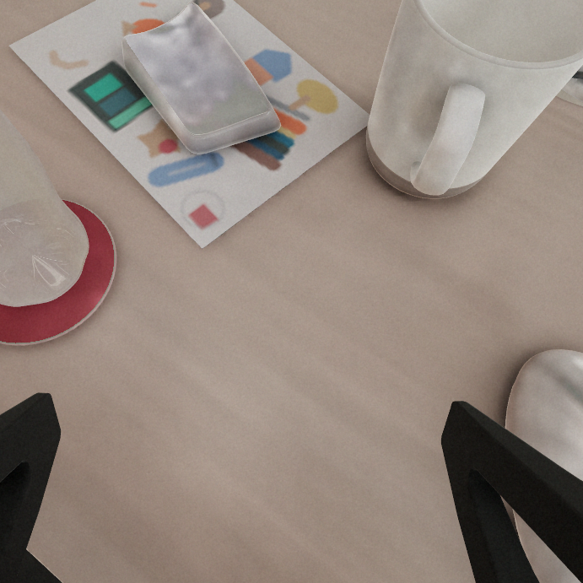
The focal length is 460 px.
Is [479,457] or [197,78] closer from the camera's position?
[479,457]

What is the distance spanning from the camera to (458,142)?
0.621 ft

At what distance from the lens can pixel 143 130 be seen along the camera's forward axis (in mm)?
294

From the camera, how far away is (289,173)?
11.38 inches

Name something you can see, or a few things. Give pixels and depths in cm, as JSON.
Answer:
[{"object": "small shiny tissue pack", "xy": [188, 78], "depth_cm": 28.8}, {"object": "white cup", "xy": [472, 24], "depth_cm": 26.1}]

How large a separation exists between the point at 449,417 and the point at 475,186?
0.222 metres

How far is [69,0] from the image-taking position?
33.5 cm

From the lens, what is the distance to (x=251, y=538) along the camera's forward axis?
217 mm

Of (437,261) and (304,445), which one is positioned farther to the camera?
(437,261)

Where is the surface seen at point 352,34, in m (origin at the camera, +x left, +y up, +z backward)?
(-0.044, 0.189, -0.339)

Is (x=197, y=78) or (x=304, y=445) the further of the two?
(x=197, y=78)

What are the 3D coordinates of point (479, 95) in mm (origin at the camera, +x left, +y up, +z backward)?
(-78, 82, -195)

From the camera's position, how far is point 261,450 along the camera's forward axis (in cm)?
23.1

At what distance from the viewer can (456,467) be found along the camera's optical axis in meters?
0.108

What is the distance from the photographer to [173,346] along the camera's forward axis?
0.247m

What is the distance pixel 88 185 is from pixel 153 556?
8.19 inches

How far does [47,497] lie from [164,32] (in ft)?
0.949

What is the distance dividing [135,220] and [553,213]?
25.7cm
